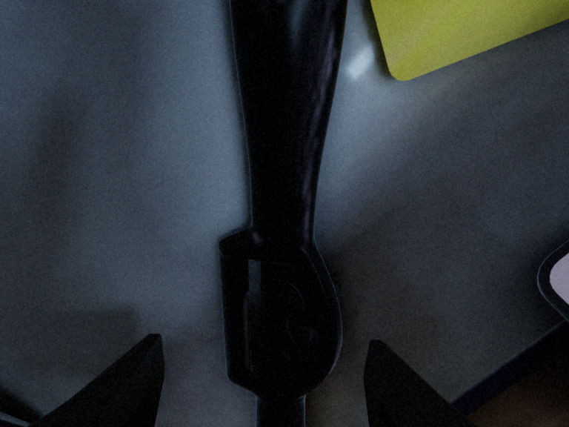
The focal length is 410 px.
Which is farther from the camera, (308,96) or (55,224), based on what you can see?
(55,224)

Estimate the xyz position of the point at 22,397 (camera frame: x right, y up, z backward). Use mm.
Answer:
(-92, -65, -145)

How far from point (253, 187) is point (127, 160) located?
0.035 meters

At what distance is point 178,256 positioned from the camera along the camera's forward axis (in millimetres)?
122

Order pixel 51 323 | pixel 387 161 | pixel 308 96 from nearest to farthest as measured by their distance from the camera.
1. pixel 308 96
2. pixel 387 161
3. pixel 51 323

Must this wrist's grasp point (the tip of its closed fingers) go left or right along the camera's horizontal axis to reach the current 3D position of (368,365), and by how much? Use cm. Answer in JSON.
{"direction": "right", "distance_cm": 2.7}

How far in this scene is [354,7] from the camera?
95 mm

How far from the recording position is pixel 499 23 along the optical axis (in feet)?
0.299

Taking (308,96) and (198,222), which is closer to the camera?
(308,96)

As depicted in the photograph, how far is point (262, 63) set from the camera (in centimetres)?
8.7

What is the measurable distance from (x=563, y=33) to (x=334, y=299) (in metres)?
0.086

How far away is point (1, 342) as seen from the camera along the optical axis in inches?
5.28

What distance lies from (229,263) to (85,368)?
0.068 meters

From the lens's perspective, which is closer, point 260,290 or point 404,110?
point 404,110

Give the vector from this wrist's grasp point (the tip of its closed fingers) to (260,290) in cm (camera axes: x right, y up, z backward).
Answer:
(-0.3, 1.3, -1.9)

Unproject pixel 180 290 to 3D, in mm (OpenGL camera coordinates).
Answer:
(-32, -24, -127)

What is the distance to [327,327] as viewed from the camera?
4.50 inches

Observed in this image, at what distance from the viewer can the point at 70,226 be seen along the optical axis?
0.117 metres

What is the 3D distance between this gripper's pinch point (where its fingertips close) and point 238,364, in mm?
29

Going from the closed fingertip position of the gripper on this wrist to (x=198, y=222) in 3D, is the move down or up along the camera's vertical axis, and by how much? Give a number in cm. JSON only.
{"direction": "up", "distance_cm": 3.5}

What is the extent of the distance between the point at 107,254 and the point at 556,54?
130 millimetres

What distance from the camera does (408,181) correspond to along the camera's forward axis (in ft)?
0.371

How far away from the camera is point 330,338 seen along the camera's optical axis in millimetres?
115

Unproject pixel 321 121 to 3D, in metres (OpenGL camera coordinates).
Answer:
(0.008, 0.021, -0.095)

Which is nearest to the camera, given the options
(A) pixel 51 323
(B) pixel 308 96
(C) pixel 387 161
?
(B) pixel 308 96

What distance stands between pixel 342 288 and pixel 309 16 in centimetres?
7.9

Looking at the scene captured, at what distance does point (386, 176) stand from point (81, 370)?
11.9cm
